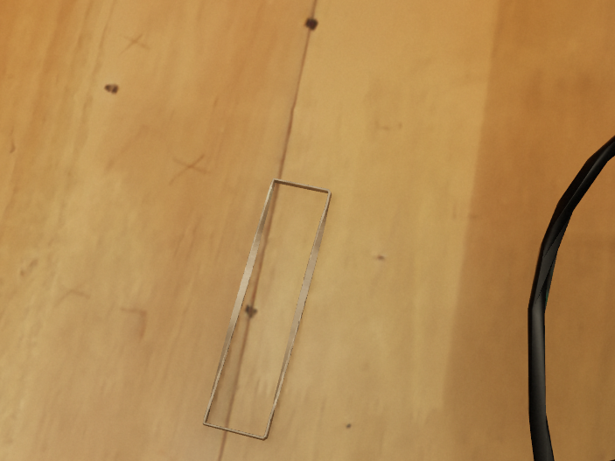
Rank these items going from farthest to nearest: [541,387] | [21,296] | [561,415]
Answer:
1. [21,296]
2. [561,415]
3. [541,387]

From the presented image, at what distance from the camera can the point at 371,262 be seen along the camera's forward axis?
42.0cm

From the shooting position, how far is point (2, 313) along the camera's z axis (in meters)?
0.42

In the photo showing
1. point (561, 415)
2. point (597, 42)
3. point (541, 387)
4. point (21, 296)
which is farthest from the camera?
point (597, 42)

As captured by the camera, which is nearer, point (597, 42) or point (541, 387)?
point (541, 387)

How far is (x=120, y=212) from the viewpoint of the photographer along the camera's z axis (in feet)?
1.42

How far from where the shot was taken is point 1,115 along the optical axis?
45.1 cm

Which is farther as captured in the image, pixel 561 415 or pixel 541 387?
pixel 561 415

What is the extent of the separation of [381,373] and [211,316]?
6.8 centimetres

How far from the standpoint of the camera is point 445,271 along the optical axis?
0.42 metres

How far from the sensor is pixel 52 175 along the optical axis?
1.444 ft

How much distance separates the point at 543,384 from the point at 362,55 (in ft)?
0.65

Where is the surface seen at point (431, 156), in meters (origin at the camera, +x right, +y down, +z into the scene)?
(0.050, -0.030, 0.435)

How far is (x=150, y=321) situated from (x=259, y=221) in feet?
0.19

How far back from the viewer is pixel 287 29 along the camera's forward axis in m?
0.46

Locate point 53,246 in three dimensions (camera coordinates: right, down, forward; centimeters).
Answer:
(-10.0, 0.6, 42.9)

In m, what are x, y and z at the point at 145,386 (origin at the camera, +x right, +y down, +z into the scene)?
(-0.061, 0.058, 0.407)

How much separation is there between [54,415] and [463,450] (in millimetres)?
151

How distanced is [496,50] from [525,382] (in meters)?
0.14

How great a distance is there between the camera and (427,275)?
0.42m

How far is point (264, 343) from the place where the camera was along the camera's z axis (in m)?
0.41

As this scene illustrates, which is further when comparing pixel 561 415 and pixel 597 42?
pixel 597 42

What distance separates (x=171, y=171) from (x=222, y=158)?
21 mm
